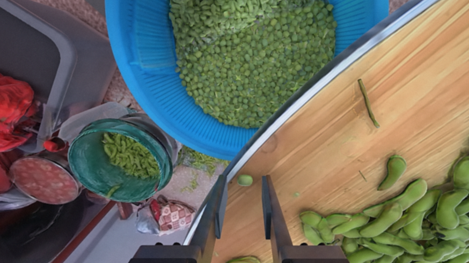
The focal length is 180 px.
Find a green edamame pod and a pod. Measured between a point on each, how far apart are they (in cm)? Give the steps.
Green edamame pod: at (388, 219), depth ≈ 16.5 cm
Pod: at (448, 213), depth ≈ 15.3 cm
Offset across the image ≈ 4.4 cm
Depth offset = 16.5 - 15.3 = 1.2 cm
Total distance = √(offset across the image² + depth offset²) = √(4.4² + 1.2²) = 4.6 cm
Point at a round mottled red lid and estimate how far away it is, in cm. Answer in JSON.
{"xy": [43, 180], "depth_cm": 74.6}
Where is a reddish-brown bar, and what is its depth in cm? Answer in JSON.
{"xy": [57, 262], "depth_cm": 74.7}
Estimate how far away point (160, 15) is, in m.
0.344
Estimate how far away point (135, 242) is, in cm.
105.0
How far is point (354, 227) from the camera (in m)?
0.178
